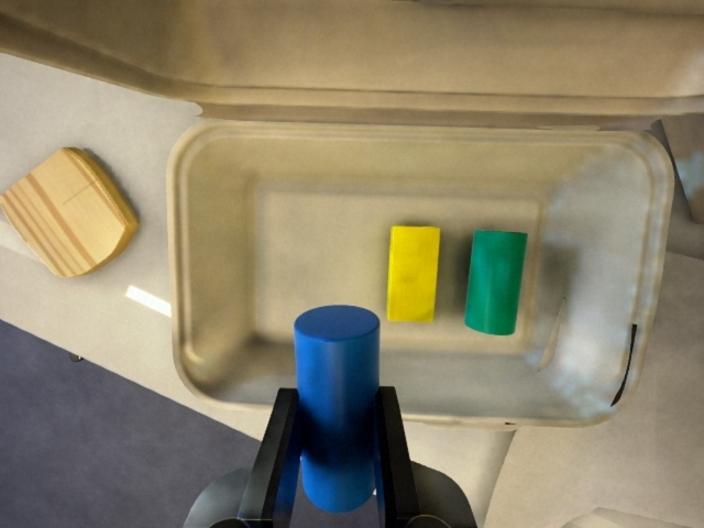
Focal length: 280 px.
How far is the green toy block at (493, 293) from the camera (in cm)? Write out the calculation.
Physical size ≈ 5.6 cm
Edges: (489, 334), (501, 231)
Size in pixels = √((501 − 489)² + (334 − 231)²) = 104 px
Depth = focal length × physical size ÷ size in pixels = 280 × 5.6 ÷ 104 = 15.1 cm
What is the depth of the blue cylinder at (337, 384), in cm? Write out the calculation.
Physical size ≈ 6.5 cm
Edges: (337, 304), (337, 512)
Size in pixels = 512 − 304 = 208 px
Depth = focal length × physical size ÷ size in pixels = 280 × 6.5 ÷ 208 = 8.8 cm
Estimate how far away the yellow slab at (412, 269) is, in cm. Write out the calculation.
Physical size ≈ 5.6 cm
Edges: (410, 320), (415, 226)
Size in pixels = √((415 − 410)² + (320 − 226)²) = 94 px
Depth = focal length × physical size ÷ size in pixels = 280 × 5.6 ÷ 94 = 16.7 cm
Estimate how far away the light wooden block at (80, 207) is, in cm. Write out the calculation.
Physical size ≈ 6.8 cm
Edges: (29, 248), (114, 182)
Size in pixels = √((114 − 29)² + (248 − 182)²) = 108 px
Depth = focal length × physical size ÷ size in pixels = 280 × 6.8 ÷ 108 = 17.6 cm
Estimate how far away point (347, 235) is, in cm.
17.8
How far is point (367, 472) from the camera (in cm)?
9.1
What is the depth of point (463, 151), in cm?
14.3
